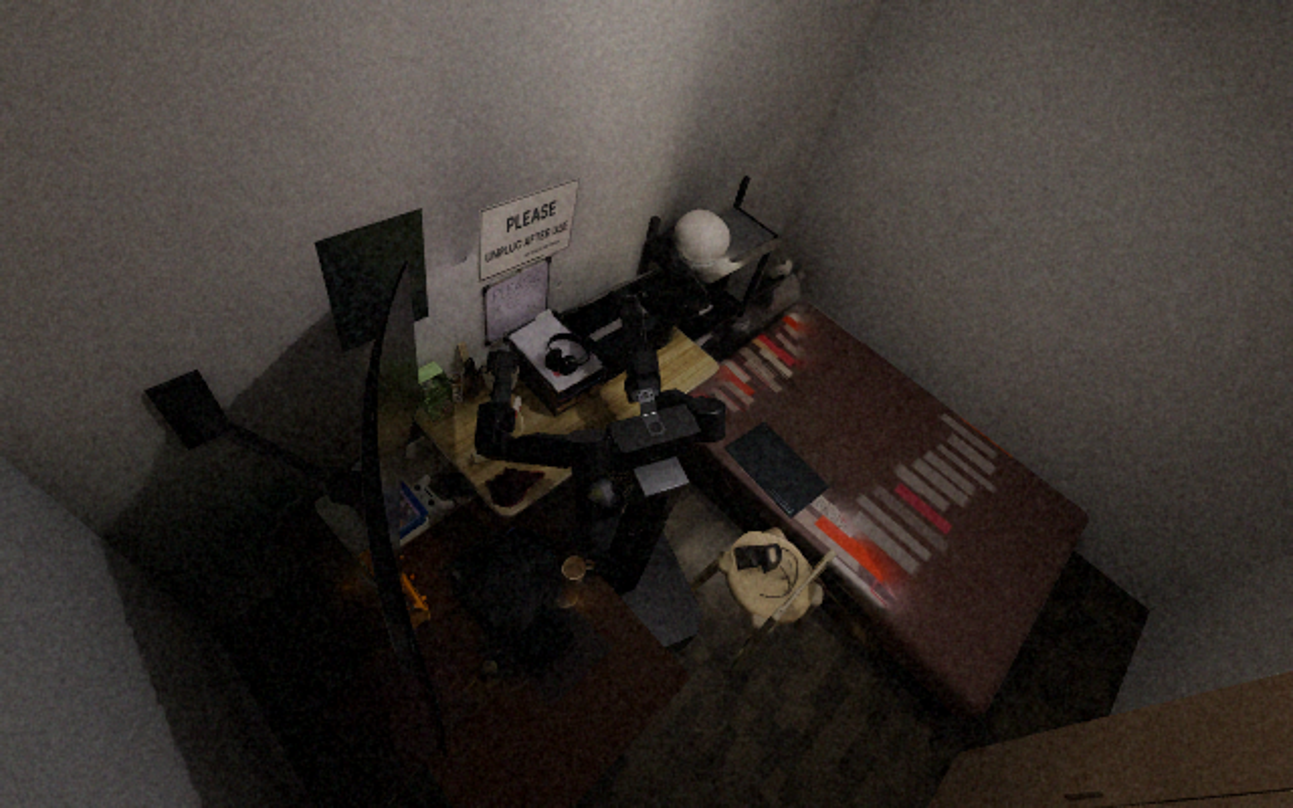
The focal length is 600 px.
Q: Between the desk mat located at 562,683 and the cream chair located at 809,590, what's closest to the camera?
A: desk mat
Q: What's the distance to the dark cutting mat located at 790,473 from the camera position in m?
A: 2.87
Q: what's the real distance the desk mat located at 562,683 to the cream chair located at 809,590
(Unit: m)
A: 1.13
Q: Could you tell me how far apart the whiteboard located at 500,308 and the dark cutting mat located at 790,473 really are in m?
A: 1.54
